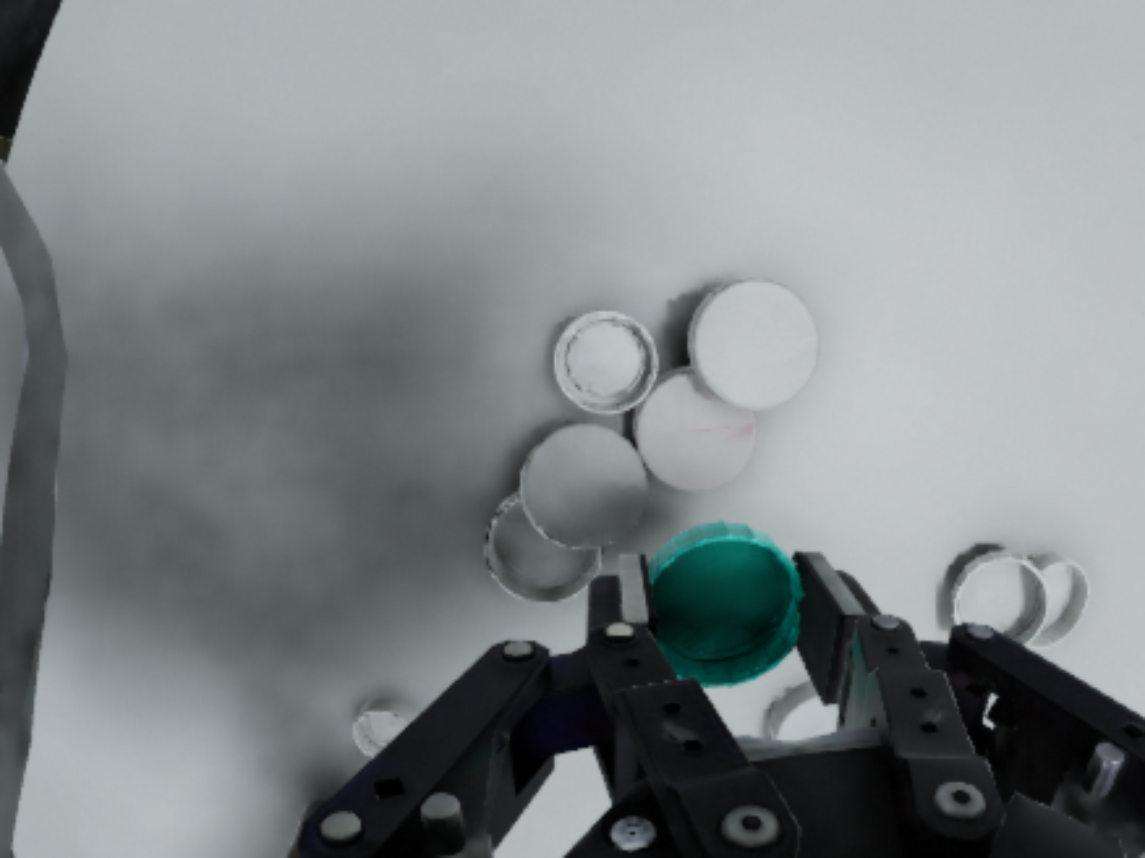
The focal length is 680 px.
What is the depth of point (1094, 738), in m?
0.080
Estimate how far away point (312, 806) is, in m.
0.271
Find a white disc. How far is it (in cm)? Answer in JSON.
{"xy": [772, 364], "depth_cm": 19.1}
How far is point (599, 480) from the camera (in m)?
0.209
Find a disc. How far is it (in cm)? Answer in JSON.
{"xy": [594, 498], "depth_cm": 20.9}
